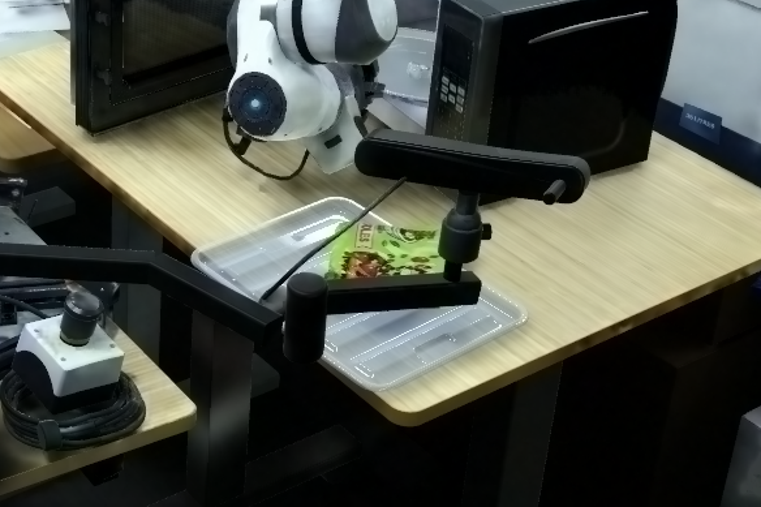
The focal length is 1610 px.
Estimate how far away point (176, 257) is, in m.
3.443
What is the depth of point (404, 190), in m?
1.942
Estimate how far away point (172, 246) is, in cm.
347.9
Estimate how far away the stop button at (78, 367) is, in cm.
157.8
